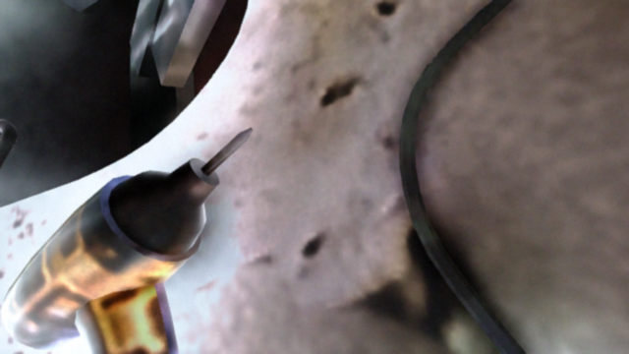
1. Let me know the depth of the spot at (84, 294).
13.9 cm
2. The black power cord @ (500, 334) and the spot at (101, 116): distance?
138.4 cm
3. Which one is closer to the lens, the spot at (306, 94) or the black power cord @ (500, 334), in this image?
the black power cord @ (500, 334)
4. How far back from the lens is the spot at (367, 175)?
15.6 cm
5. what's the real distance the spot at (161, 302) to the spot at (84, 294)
3.5 cm
